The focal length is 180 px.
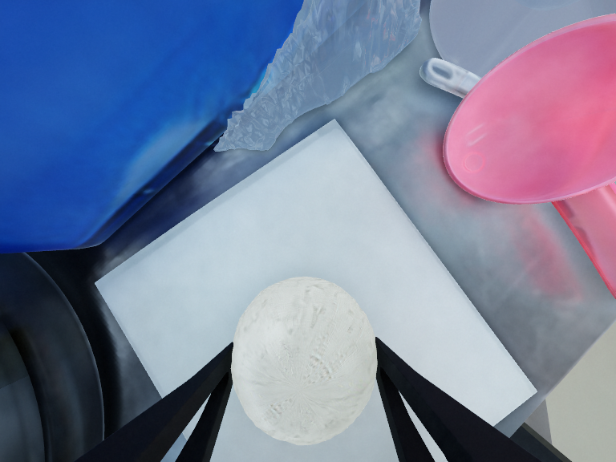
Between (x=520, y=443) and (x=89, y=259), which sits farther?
(x=520, y=443)

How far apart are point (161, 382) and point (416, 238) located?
0.791 feet

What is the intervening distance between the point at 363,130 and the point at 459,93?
0.079 meters

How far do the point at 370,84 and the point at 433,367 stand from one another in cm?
25.0

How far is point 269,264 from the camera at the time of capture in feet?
0.505

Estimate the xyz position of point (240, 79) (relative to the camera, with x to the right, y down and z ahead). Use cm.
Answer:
(-4.9, -11.0, 13.2)

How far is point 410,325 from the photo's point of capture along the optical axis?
149 millimetres

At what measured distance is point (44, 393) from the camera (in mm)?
117

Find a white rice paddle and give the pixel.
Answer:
(460, 80)

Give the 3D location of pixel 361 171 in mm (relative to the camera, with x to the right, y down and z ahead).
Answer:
(46, -52, 159)

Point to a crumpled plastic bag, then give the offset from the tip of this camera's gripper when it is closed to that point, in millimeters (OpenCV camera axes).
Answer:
(302, 62), offset (-2, -198, 21)

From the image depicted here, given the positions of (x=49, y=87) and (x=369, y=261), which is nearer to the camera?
(x=49, y=87)

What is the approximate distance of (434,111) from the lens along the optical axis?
0.547ft

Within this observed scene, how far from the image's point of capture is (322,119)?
0.550 feet

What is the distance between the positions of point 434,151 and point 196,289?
0.786 ft

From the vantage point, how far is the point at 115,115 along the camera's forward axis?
9.6 centimetres

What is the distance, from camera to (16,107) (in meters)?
0.072

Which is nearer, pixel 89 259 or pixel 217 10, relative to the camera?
pixel 217 10

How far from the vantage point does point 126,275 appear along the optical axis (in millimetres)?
155
